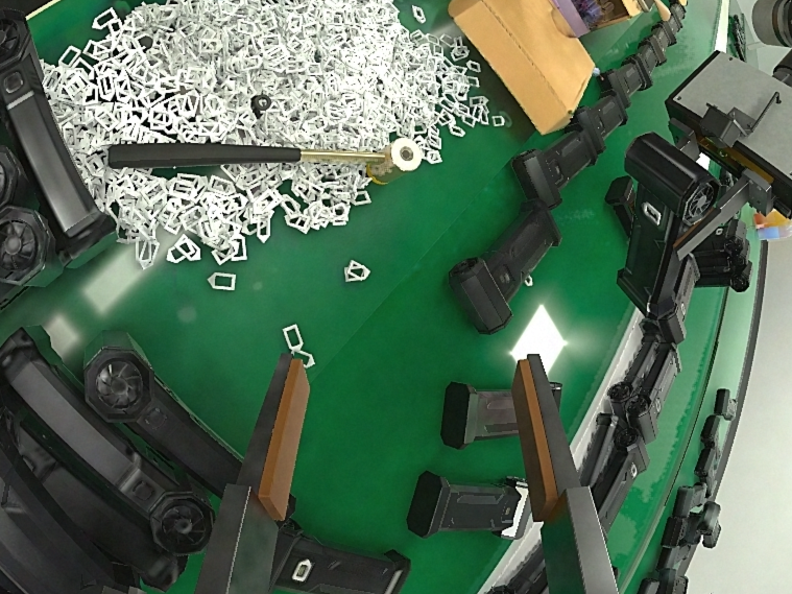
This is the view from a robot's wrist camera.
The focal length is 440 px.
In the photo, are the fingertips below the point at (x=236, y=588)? No.
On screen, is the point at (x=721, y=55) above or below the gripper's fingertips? Above.
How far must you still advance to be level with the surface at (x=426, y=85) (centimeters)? 33.4
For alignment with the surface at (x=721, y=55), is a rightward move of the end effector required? Yes.
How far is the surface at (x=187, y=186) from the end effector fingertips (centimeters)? 21.3
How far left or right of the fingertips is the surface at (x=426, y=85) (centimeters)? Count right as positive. 1.0
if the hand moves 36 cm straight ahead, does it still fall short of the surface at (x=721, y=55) No.
